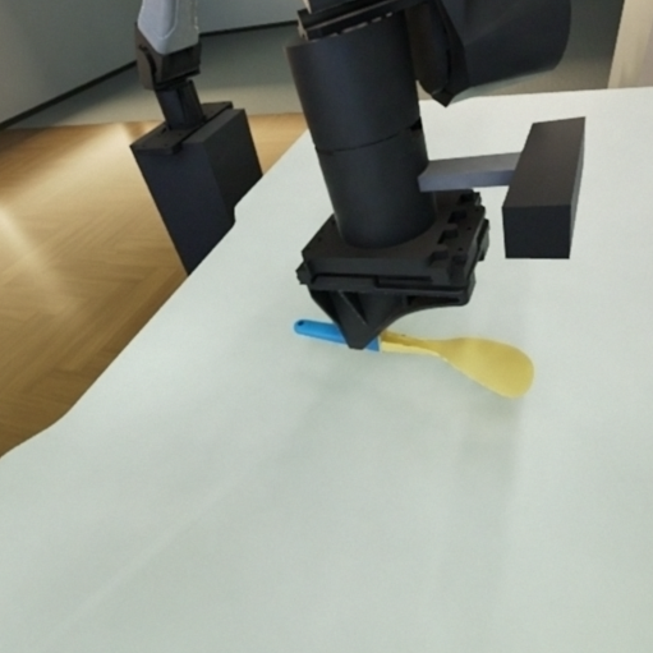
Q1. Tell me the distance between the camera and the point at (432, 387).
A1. 36 centimeters from the camera.

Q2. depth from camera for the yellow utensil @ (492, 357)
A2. Its depth is about 30 centimeters.

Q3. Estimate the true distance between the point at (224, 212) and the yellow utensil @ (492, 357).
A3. approx 57 centimeters

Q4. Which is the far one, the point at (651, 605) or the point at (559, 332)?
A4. The more distant is the point at (559, 332).

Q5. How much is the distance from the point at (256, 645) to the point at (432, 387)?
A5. Best guess: 20 centimeters.

